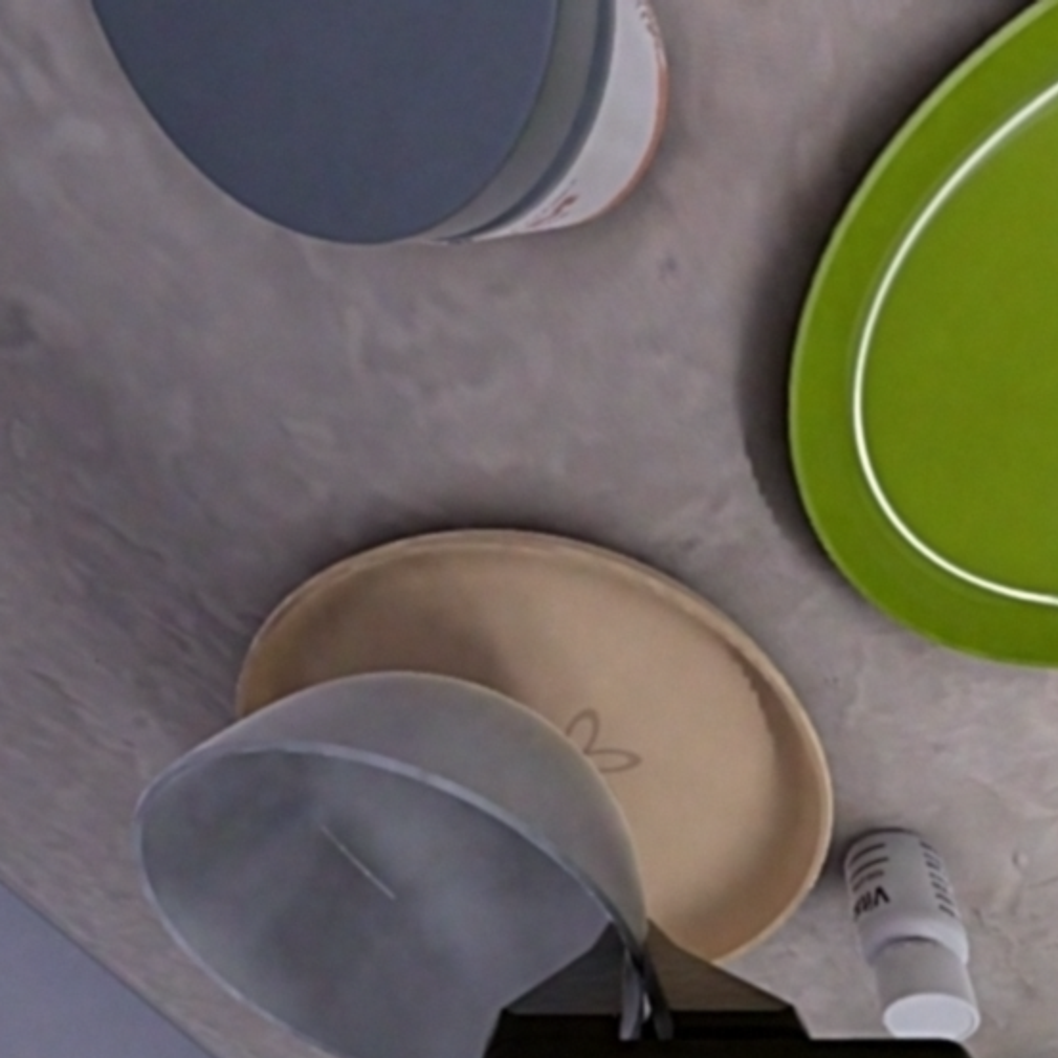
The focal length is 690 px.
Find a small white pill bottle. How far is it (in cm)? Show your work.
Location: (915, 903)
Edges: (894, 832), (912, 944)
Size in pixels = sqrt((912 - 894)**2 + (944 - 832)**2) = 113 px
Real size ~ 3.9 cm
Distance from the camera = focal length * real size / size in pixels = 690 * 3.9 / 113 = 23.8 cm
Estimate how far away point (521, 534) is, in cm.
18.8
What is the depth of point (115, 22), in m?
0.069
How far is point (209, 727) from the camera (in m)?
0.278
